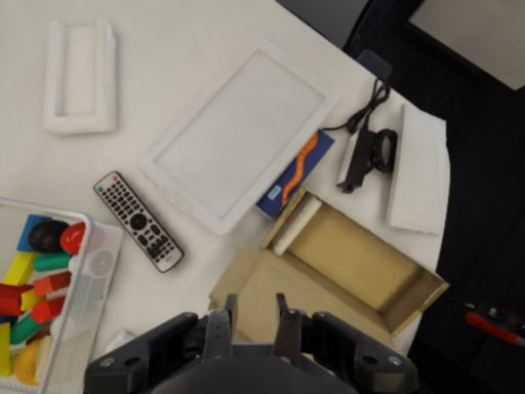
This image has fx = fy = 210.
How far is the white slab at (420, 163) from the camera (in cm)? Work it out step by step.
Real span ≈ 23.3 cm
Opposite edges: (412, 230), (427, 114)
Span in the image = √((427 - 412)² + (230 - 114)²) = 117 px
Depth = focal length · real span / span in the image = 210 · 23.3 / 117 = 41.8 cm
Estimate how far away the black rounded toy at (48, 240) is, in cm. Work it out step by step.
Real span ≈ 5.5 cm
Opposite edges: (48, 219), (48, 254)
Span in the image = 254 - 219 = 35 px
Depth = focal length · real span / span in the image = 210 · 5.5 / 35 = 33.0 cm
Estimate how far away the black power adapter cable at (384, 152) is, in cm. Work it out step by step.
Real span ≈ 7.8 cm
Opposite edges: (379, 171), (390, 130)
Span in the image = √((390 - 379)² + (171 - 130)²) = 42 px
Depth = focal length · real span / span in the image = 210 · 7.8 / 42 = 39.0 cm
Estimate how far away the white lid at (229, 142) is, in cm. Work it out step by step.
Real span ≈ 33.3 cm
Opposite edges: (176, 205), (298, 63)
Span in the image = √((298 - 176)² + (205 - 63)²) = 187 px
Depth = focal length · real span / span in the image = 210 · 33.3 / 187 = 37.4 cm
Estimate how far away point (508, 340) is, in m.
0.341
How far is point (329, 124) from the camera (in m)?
0.430
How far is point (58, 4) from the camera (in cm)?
44.7
